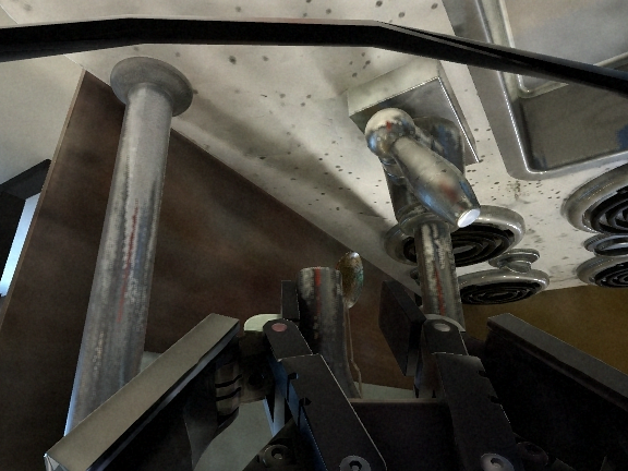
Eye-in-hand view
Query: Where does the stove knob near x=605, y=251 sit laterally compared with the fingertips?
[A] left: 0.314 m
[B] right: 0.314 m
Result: B
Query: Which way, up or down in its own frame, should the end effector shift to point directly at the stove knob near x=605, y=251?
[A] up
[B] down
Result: B
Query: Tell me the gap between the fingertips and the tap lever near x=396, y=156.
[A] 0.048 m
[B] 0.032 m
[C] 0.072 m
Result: C
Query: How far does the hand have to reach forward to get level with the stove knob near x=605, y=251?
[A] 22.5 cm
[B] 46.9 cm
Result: A
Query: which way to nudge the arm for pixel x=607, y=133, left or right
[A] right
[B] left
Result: A
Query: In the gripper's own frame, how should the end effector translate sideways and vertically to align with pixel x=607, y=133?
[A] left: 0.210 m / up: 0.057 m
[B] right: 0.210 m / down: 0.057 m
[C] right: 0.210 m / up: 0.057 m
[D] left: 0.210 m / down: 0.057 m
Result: C
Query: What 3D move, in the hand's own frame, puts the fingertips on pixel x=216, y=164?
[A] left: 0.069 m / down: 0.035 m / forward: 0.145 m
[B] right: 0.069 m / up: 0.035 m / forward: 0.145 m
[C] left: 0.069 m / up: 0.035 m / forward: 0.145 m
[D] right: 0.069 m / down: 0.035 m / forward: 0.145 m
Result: C
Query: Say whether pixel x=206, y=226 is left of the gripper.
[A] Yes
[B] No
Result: A
